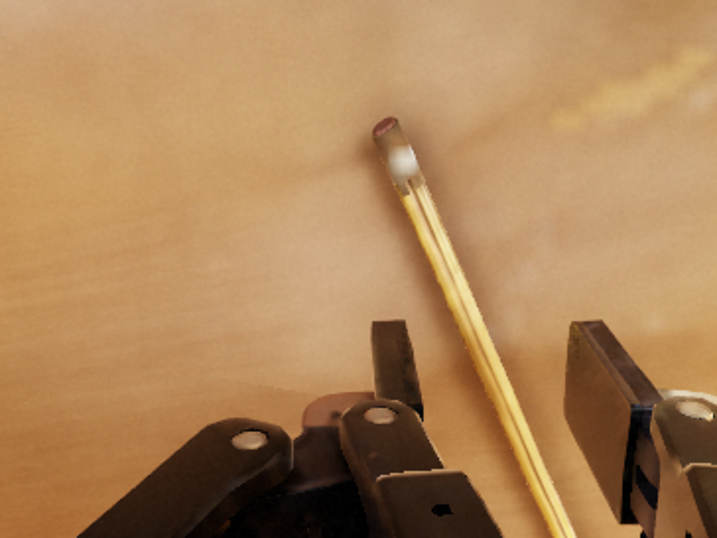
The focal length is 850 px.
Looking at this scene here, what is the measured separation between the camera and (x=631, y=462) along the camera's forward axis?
13.6cm

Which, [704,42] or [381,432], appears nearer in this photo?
[381,432]

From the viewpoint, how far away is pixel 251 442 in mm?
117

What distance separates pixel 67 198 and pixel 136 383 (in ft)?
0.188

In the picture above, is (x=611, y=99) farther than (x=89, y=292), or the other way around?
(x=89, y=292)

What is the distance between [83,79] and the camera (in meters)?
0.184

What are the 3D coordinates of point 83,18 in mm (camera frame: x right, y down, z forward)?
(-57, -52, 177)

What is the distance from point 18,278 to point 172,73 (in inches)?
2.85

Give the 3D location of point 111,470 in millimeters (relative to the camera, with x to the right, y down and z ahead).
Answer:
(-72, 59, 253)

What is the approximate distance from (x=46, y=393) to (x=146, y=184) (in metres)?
0.077

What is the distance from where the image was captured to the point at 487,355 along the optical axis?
208mm

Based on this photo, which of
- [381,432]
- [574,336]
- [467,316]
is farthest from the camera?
[467,316]

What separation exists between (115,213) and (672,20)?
0.130m

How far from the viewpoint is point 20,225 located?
0.208 metres

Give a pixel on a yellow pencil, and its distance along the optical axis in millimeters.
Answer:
(540,479), 230 millimeters

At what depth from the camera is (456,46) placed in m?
0.172

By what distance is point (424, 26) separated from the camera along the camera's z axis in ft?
0.560

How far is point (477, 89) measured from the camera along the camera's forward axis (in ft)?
0.580
